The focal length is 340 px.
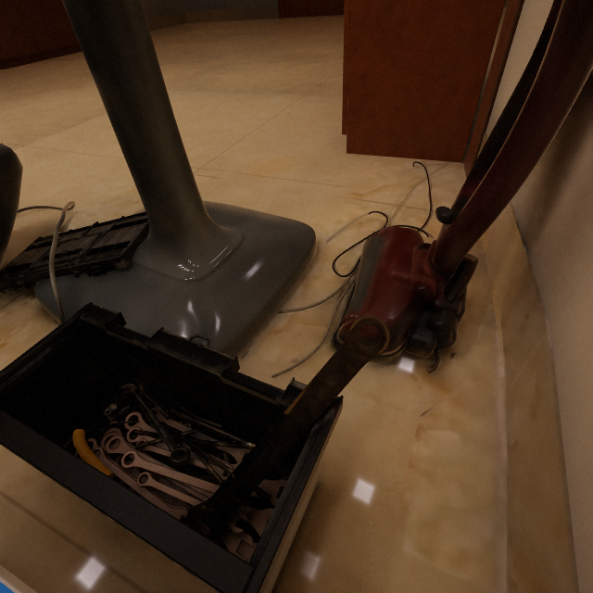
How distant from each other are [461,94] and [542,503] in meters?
0.85

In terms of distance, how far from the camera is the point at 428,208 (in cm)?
74.1

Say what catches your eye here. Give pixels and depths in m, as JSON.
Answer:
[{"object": "spanner", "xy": [123, 447], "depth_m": 0.362}, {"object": "large wrench", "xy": [327, 392], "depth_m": 0.279}]

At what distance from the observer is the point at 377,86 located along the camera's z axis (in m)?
0.85

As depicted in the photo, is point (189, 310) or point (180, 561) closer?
point (180, 561)

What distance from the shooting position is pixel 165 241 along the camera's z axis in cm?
53.0

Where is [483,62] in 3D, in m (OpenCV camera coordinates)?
(0.410, -0.513, 0.746)

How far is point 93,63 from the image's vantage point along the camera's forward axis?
388mm

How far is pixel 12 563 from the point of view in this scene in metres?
0.33

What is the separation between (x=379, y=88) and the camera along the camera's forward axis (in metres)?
0.85

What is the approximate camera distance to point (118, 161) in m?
1.08

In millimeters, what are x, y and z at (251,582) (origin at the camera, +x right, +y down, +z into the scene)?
(-27, 174, 207)

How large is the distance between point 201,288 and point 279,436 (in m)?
0.28

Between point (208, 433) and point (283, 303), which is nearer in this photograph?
point (208, 433)

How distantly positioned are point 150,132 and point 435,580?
0.56 metres

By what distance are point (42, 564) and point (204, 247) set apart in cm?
40.5

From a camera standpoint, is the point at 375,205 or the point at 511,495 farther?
the point at 375,205

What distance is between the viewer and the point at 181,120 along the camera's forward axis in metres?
1.35
